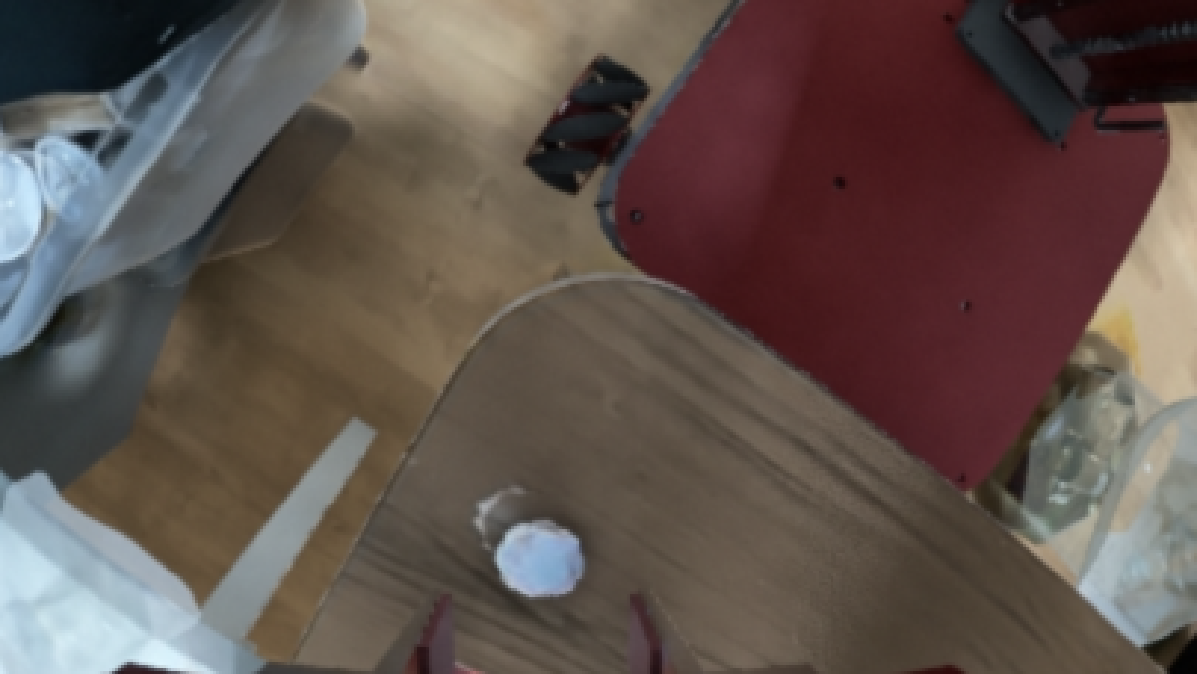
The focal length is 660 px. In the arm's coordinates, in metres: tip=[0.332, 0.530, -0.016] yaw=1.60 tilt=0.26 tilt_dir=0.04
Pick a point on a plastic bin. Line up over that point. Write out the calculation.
Plastic bin: pixel (246, 84)
Where the gripper would land: (541, 594)
Offset right in the picture ~ -0.216 m
Offset up in the picture ~ 0.217 m
Picture right, in the arm's axes = (cos(yaw), sin(yaw)) = (cos(1.60), sin(1.60)) = (-0.029, 1.000)
Picture up, in the arm's axes = (-sin(yaw), cos(yaw)) = (-1.000, -0.029)
Move = offset right * picture right + offset up * picture up = -0.216 * (-0.029, 1.000) + 0.217 * (-1.000, -0.029) = (-0.211, -0.222) m
New position = tip + move = (0.332, 0.530) + (-0.211, -0.222) = (0.121, 0.308) m
Distance to move = sqrt((-0.211)**2 + (-0.222)**2) = 0.306 m
Already lined up (within 0.02 m)? 0.306 >= 0.02, so no
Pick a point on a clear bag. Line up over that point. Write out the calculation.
Clear bag: pixel (33, 592)
Where the gripper would land: (541, 594)
Offset right in the picture ~ -0.263 m
Offset up in the picture ~ -0.052 m
Picture right, in the arm's axes = (cos(yaw), sin(yaw)) = (cos(1.60), sin(1.60)) = (-0.029, 1.000)
Picture up, in the arm's axes = (-sin(yaw), cos(yaw)) = (-1.000, -0.029)
Move = offset right * picture right + offset up * picture up = -0.263 * (-0.029, 1.000) + (-0.052) * (-1.000, -0.029) = (0.060, -0.261) m
New position = tip + move = (0.332, 0.530) + (0.060, -0.261) = (0.392, 0.269) m
Distance to move = sqrt(0.060**2 + (-0.261)**2) = 0.268 m
Already lined up (within 0.02 m)? 0.268 >= 0.02, so no
